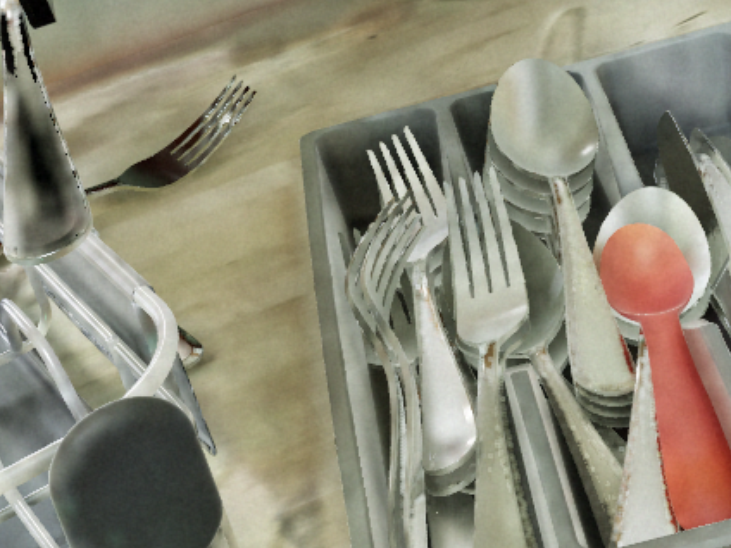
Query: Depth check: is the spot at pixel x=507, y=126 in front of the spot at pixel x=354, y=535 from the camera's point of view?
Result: No.
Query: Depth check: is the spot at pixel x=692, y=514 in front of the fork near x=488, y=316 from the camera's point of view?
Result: Yes.
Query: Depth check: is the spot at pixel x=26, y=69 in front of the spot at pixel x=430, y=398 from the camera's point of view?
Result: Yes.
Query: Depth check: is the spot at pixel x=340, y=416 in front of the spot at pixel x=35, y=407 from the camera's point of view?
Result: Yes.
